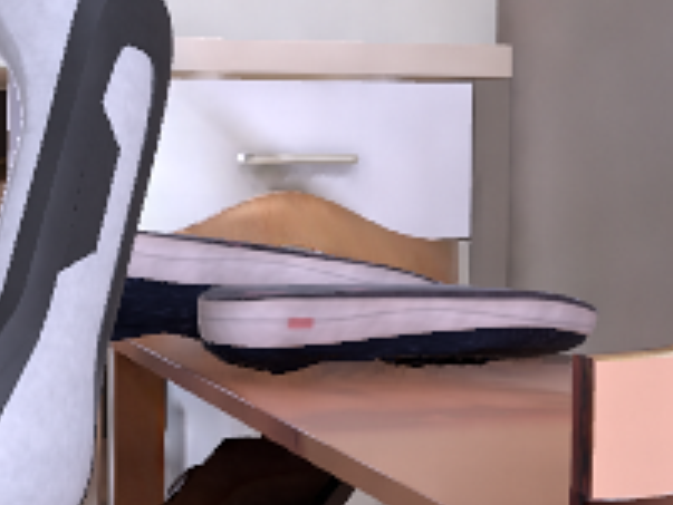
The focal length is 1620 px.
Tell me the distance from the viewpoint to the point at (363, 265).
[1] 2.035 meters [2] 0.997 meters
2
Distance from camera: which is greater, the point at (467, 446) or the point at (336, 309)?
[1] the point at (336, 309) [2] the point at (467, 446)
1
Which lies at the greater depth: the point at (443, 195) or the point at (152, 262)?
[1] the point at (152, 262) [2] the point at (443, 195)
2
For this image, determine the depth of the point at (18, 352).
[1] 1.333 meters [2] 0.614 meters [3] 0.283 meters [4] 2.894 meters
2
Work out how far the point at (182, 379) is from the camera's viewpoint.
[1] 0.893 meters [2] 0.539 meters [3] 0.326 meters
1
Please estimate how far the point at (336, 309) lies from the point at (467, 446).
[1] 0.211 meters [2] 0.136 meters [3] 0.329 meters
1
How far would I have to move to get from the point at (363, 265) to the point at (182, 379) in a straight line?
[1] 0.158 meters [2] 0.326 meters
1
